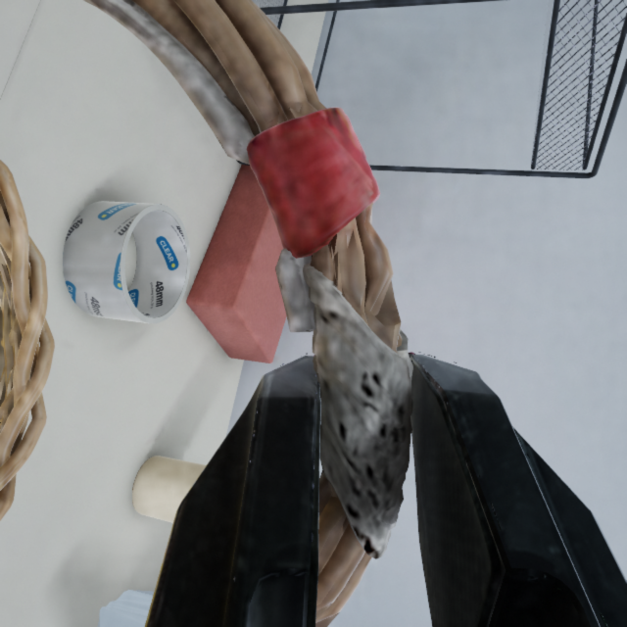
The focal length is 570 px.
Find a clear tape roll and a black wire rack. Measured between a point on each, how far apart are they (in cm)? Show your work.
Clear tape roll: pixel (157, 262), depth ≈ 45.6 cm
Black wire rack: pixel (574, 63), depth ≈ 38.9 cm
Gap in the image plane ≈ 32.9 cm
Depth gap = 45.6 - 38.9 = 6.7 cm
Straight-line distance = √(gap in the image plane² + depth gap²) = √(32.9² + 6.7²) = 33.6 cm
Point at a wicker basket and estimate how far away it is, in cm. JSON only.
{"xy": [262, 94], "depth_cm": 8.0}
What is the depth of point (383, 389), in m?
0.08
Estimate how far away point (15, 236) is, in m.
0.20
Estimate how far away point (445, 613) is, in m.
0.07
